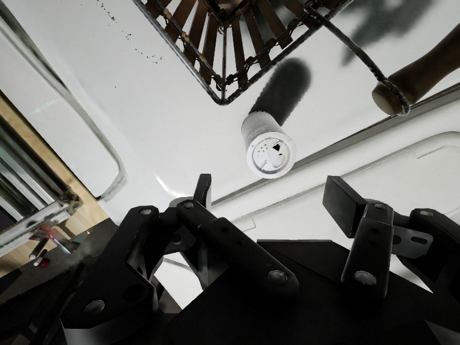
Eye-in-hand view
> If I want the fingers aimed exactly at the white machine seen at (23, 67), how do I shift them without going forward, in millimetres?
257 mm to the left and 69 mm up to line up with the white machine seen at (23, 67).
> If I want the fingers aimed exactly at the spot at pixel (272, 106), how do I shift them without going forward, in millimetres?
24 mm to the right and 30 mm up to line up with the spot at pixel (272, 106).
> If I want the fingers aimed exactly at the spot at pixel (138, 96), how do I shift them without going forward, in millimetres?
122 mm to the left and 41 mm up to line up with the spot at pixel (138, 96).
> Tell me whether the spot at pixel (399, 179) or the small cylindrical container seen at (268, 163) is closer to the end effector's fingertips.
The small cylindrical container seen at (268, 163) is nearer.
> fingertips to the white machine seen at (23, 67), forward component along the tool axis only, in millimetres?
Something like 159 mm.
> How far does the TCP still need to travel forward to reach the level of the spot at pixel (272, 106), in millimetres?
128 mm in the pointing direction.
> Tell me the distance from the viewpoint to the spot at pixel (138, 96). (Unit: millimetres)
271 mm or so.
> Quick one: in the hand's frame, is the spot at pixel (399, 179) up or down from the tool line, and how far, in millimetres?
For the arm to point straight at the spot at pixel (399, 179), its up/down shift in the gripper's frame is 52 mm down.
